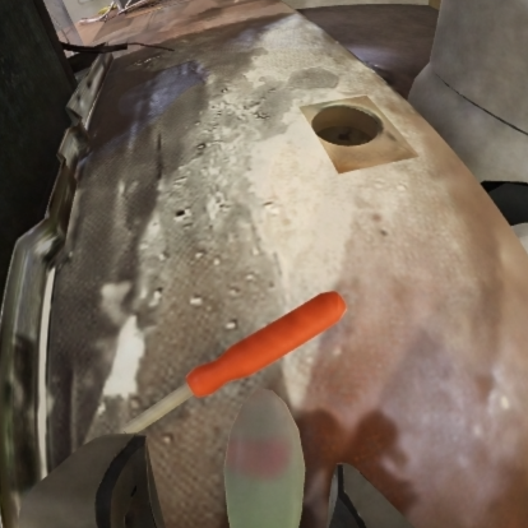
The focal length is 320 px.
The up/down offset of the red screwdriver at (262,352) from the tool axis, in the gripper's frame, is 2.2 cm up.
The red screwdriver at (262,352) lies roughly 4.8 cm from the fingertips.
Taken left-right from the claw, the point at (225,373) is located 0.9 cm left.
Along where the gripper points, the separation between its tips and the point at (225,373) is 4.0 cm.
